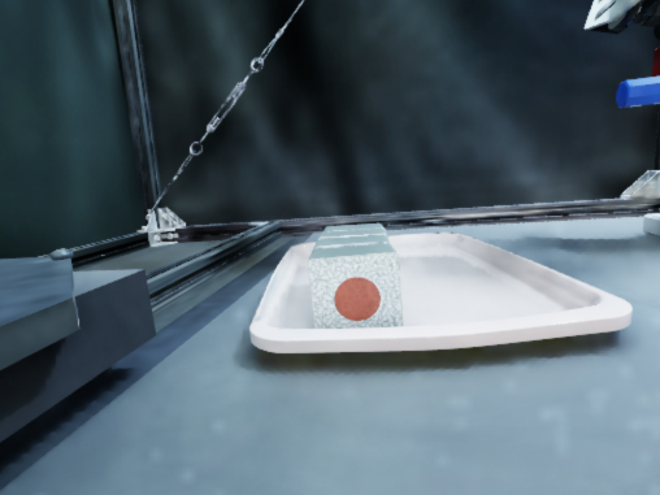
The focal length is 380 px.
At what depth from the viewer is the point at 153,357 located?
0.534 ft

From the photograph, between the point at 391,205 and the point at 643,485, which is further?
the point at 391,205

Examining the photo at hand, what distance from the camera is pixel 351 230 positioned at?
217 mm

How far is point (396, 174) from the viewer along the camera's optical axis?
0.469m

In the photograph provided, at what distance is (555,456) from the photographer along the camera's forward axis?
0.307ft

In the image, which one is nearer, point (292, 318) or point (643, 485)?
point (643, 485)

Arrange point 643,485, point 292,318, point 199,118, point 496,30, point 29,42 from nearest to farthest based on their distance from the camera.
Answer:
point 643,485 → point 292,318 → point 29,42 → point 496,30 → point 199,118

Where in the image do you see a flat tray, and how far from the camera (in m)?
(517, 294), 0.201 m

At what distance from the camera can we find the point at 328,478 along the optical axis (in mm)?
90

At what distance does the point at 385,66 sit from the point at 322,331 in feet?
1.293

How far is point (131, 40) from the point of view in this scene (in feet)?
1.504

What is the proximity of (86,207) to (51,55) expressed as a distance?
0.151 meters

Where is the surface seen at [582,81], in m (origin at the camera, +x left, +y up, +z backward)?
(-0.270, 0.178, -0.421)

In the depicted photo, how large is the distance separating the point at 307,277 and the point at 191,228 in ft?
0.959

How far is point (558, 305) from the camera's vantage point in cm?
18.2

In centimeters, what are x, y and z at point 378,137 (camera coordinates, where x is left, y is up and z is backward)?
(-5.8, 13.4, -46.4)

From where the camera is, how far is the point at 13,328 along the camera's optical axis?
0.266 ft

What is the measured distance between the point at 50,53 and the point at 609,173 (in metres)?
0.595
